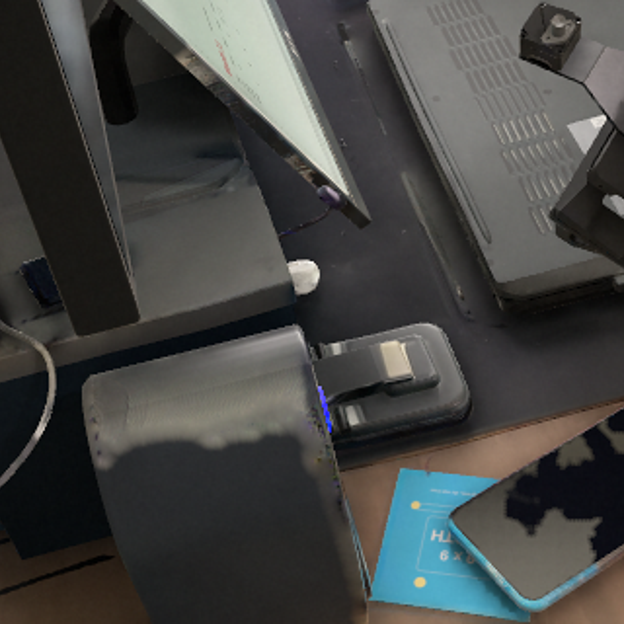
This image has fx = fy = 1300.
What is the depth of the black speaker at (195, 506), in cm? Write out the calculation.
True size ≈ 11.0 cm
Edge pixels: (111, 528), (339, 471)
Size in the image = √((339 − 111)² + (528 − 471)²) = 235 px
Distance from the camera = focal length × true size ÷ size in the image = 1300 × 11.0 ÷ 235 = 60.9 cm
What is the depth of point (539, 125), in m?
0.942
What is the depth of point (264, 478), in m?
0.608
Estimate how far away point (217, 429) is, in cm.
61.3
